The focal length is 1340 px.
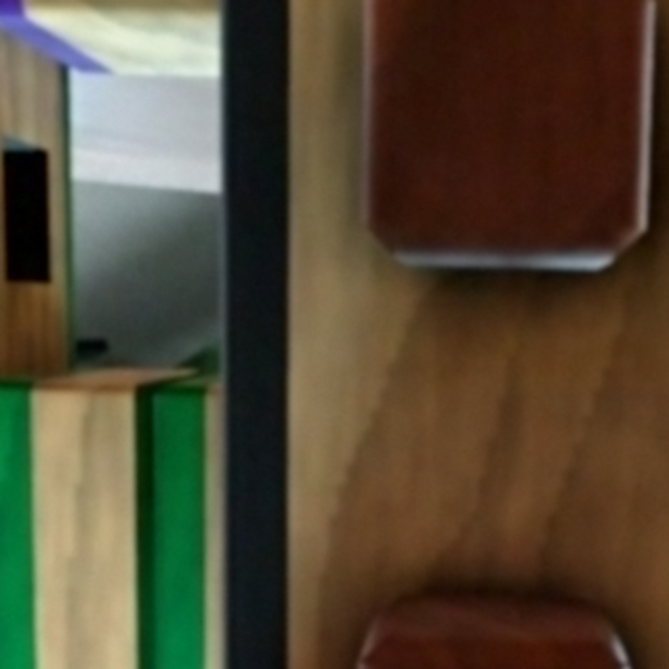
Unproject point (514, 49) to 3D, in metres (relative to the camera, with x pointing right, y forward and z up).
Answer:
(0.008, 0.063, 0.013)

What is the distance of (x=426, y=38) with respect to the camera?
0.208 ft

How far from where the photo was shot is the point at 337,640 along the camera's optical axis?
76 millimetres

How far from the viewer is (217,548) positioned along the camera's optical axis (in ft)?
0.410

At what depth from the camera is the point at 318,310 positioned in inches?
2.97

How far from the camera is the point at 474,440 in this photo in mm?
75

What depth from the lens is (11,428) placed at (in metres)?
0.127

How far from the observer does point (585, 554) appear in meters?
0.074

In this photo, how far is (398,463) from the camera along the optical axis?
7.5 cm

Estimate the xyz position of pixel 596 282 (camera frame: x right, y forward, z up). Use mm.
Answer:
(14, 74, 3)

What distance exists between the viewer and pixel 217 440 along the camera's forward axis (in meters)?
0.125
